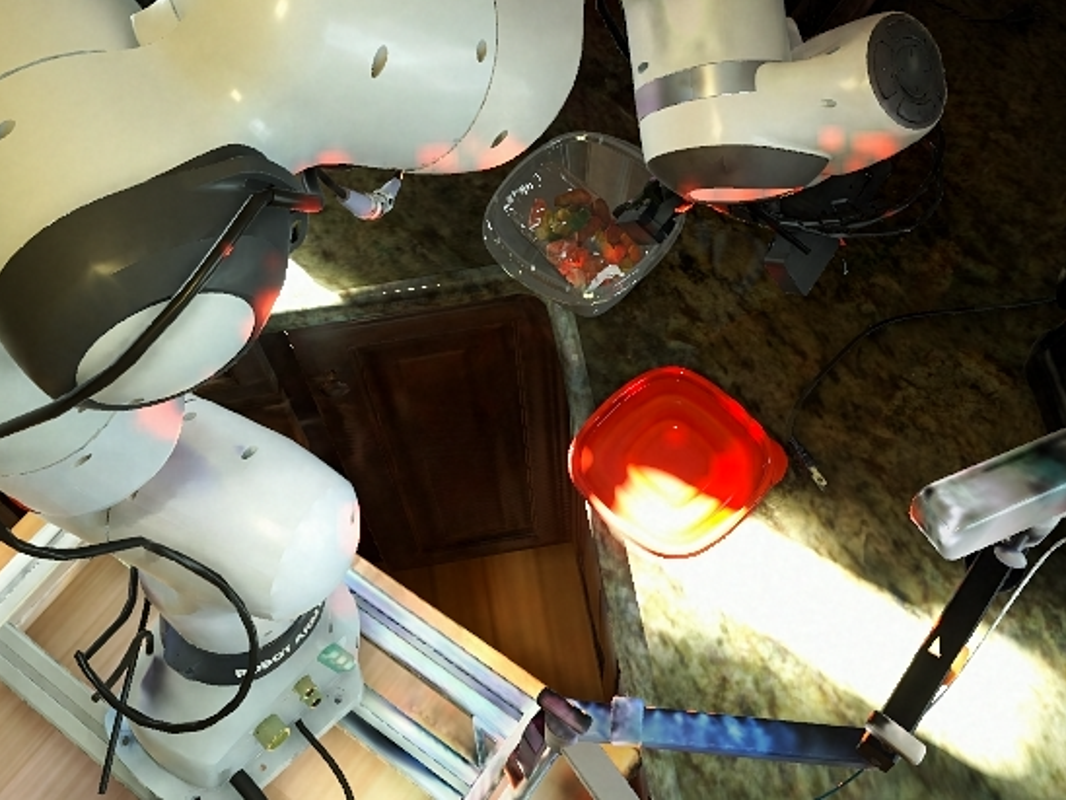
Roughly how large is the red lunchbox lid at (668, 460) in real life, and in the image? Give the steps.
Physical span: about 16.0 cm
Endpoints: (608, 399), (736, 528)
Span in pixels = sqrt((736 - 608)^2 + (528 - 399)^2) = 182 px
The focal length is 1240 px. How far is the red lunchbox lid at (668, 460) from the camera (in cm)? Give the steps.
Distance = focal length * physical span / span in pixels = 1240 * 16.0 / 182 = 109.0 cm
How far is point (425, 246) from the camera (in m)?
1.190
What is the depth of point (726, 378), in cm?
111.5
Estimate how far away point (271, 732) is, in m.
0.965
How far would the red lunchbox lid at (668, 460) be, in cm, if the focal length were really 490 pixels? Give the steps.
Distance = focal length * physical span / span in pixels = 490 * 16.0 / 182 = 43.1 cm
